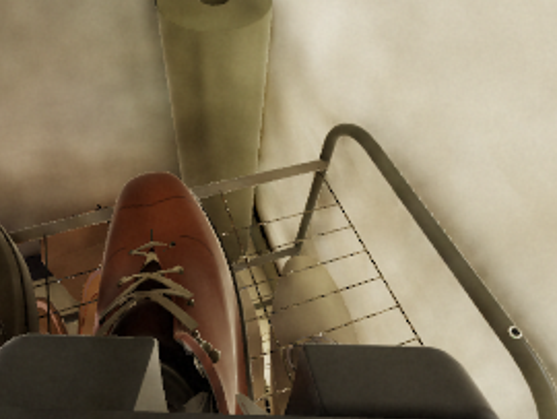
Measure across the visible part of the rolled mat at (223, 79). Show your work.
Real size ≈ 13.0 cm
Edge pixels: (169, 88), (265, 73)
Size in the image = √((265 − 169)² + (88 − 73)²) = 97 px
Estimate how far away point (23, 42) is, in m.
0.481
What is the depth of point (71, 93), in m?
0.558
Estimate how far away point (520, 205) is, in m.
0.232
